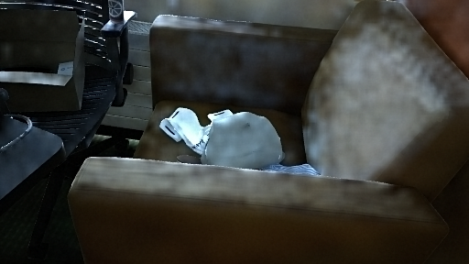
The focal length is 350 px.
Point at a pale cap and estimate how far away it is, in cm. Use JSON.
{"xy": [228, 142], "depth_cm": 89.7}
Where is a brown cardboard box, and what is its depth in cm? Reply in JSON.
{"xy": [65, 41], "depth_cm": 117.2}
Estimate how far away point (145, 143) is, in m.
1.063
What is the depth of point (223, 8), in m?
1.256
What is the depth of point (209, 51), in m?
1.132
